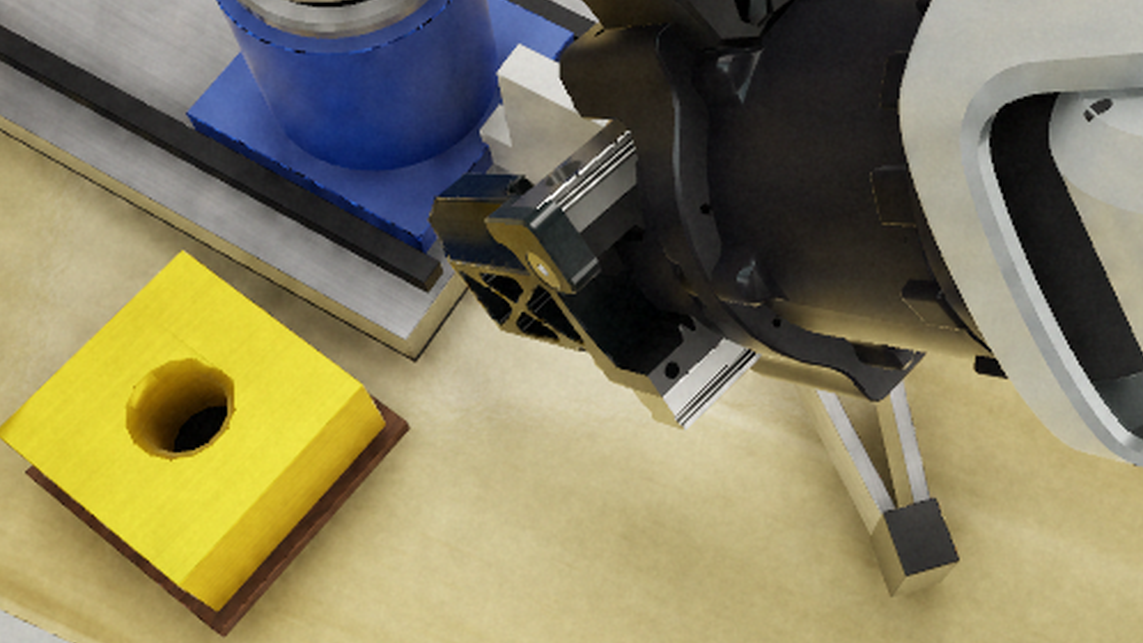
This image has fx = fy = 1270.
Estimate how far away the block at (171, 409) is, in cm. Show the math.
Actual size: about 5.7 cm
Endpoints: (88, 339), (316, 532)
Size in pixels = sqrt((316 - 88)^2 + (532 - 339)^2) = 299 px
Depth = focal length * actual size / size in pixels = 1270 * 5.7 / 299 = 24.2 cm
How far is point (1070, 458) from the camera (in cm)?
26.7
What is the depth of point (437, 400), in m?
0.268
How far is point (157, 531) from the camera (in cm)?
22.9
